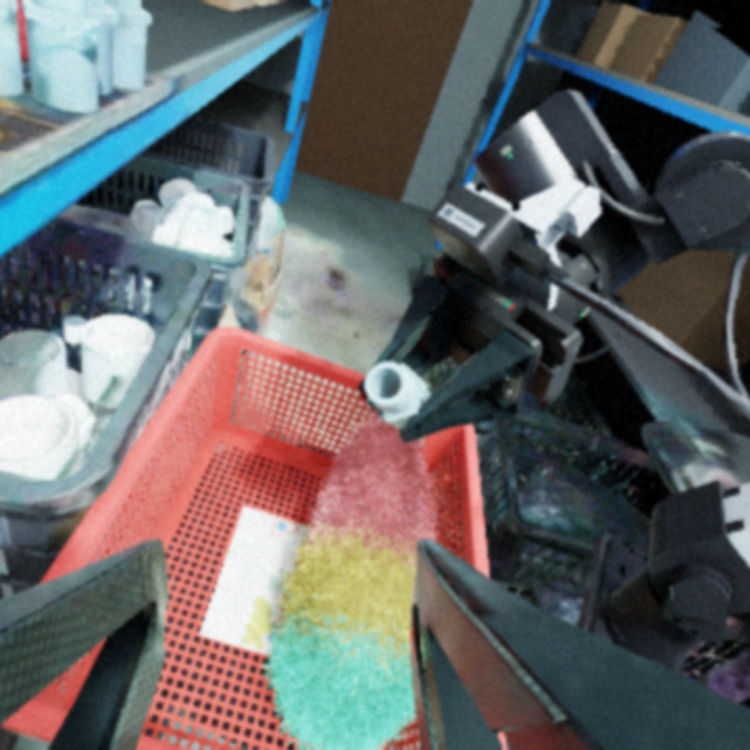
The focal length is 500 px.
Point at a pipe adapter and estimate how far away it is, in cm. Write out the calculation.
Pixel: (392, 405)
Opposite edges: (372, 368), (416, 413)
Size in the image = sqrt((416 - 372)^2 + (413 - 368)^2) = 63 px
Physical size ≈ 3.6 cm
Distance from the camera = focal length * physical size / size in the image = 500 * 3.6 / 63 = 28.6 cm
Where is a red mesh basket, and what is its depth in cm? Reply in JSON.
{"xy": [253, 615], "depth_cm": 41.2}
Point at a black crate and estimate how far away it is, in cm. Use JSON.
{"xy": [42, 521], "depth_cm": 31.5}
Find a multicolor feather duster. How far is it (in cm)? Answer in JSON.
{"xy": [361, 684], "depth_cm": 32.3}
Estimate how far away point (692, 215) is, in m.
0.262
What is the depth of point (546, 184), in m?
0.309
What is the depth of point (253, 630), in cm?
40.3
